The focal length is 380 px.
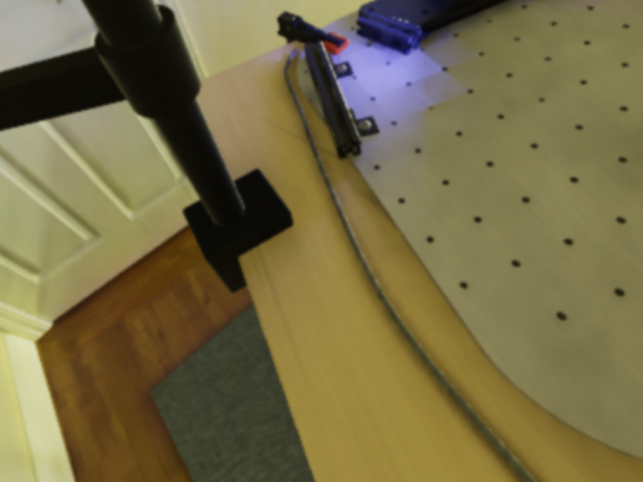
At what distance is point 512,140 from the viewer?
34.1 cm

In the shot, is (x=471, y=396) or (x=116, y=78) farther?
(x=471, y=396)

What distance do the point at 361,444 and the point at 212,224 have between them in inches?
7.15

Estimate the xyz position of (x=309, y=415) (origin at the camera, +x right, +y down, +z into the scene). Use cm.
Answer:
(-1.4, 10.9, 26.1)

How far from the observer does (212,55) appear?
3.098 feet

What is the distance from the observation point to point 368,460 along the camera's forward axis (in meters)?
0.251

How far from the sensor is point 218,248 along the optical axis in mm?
293

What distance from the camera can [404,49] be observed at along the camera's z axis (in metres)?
0.394

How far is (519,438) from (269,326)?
15.6cm

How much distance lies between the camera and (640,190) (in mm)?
315

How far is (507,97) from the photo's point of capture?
14.28 inches

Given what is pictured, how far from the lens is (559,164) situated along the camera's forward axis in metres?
0.328

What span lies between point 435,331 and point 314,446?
0.107 metres

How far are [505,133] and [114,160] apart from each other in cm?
96.6

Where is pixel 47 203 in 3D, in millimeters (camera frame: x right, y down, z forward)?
(-761, -100, 896)

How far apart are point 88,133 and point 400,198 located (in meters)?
0.874

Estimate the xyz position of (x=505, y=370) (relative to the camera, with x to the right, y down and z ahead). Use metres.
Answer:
(0.101, 0.073, 0.265)

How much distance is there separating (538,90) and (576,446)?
0.892 ft

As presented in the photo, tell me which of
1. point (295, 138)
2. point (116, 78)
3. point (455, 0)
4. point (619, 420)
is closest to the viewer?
point (116, 78)

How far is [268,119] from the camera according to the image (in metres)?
0.382

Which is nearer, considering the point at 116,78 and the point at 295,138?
the point at 116,78

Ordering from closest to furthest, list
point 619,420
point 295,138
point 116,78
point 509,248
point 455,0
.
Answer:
1. point 116,78
2. point 619,420
3. point 509,248
4. point 295,138
5. point 455,0

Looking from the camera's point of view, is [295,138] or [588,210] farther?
[295,138]
